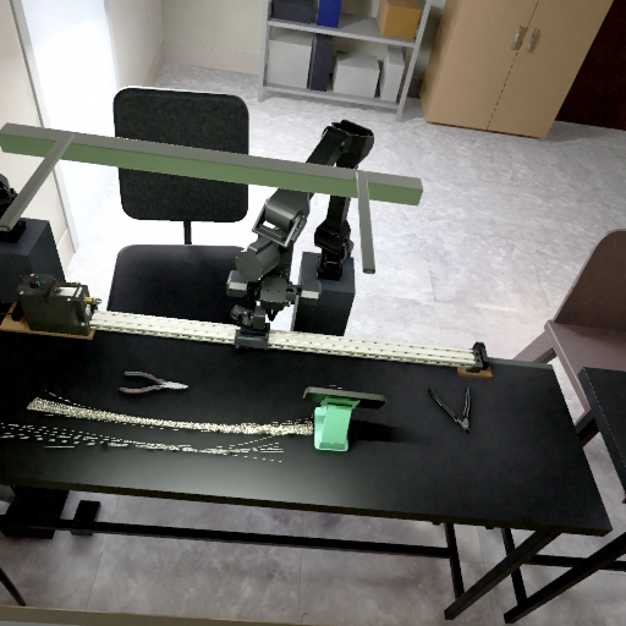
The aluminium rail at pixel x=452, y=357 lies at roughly 1177 mm from the camera.
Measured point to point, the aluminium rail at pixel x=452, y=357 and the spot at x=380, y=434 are 264 mm apart.
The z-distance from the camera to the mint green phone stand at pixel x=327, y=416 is 963 mm.
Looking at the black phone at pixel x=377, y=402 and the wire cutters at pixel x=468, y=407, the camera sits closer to the black phone.
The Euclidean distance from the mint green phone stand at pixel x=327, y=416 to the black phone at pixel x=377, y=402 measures 96 mm.
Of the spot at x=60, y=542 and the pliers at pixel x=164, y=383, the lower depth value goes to the pliers at pixel x=164, y=383.
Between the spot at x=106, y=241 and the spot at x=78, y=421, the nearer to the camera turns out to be the spot at x=78, y=421.
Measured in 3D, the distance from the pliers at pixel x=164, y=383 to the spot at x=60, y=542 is 881 mm.
